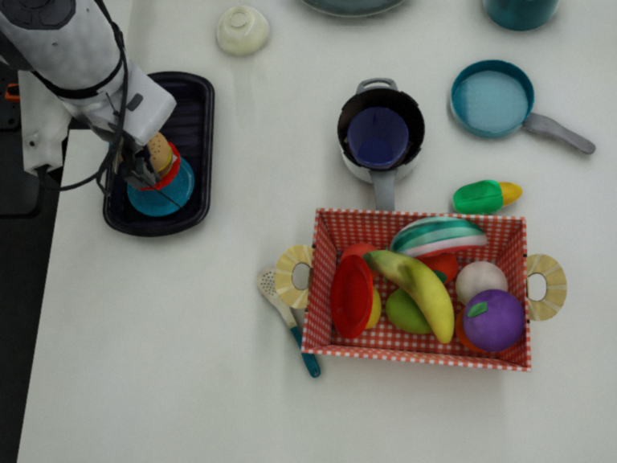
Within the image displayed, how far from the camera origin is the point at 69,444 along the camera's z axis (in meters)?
0.950

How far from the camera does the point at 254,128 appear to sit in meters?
1.069

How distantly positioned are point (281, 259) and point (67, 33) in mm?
356

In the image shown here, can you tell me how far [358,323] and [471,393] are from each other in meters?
0.170

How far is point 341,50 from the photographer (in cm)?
109.4

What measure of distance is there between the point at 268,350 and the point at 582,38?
0.633 metres

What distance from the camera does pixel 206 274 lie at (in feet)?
3.292

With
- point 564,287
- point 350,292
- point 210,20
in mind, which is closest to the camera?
point 564,287

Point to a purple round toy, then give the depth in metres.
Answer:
(494,312), 0.818 metres

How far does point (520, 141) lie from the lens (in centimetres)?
101.0

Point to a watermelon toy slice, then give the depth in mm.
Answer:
(427, 241), 870 mm

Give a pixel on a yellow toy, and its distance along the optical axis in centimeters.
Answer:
[384, 260], 88.3 centimeters

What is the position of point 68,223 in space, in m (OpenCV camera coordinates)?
(-0.348, -0.012, 1.055)

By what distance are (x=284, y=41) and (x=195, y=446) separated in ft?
1.979

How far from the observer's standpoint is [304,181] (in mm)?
1031

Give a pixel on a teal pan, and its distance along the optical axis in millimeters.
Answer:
(504,95), 1033 millimeters

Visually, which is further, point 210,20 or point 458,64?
point 210,20

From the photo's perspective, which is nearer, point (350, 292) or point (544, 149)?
point (350, 292)

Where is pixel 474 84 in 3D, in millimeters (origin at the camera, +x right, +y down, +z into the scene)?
(238, -210, 1043)

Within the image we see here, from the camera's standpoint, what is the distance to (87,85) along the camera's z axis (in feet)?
2.418

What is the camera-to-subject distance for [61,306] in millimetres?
1014
